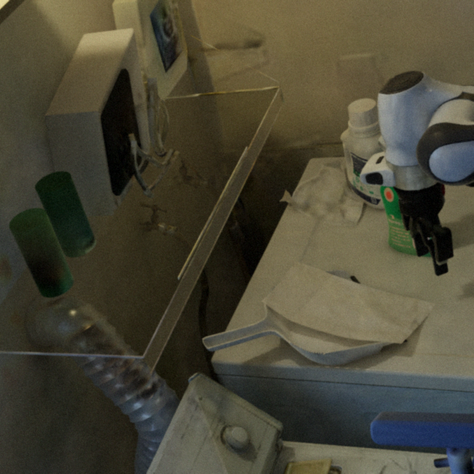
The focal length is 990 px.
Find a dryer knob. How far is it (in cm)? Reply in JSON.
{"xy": [238, 444], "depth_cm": 160.9}
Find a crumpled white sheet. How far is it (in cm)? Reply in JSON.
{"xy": [328, 185], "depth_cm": 215.0}
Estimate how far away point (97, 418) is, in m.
1.981
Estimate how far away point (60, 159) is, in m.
1.834
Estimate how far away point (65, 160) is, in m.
1.831
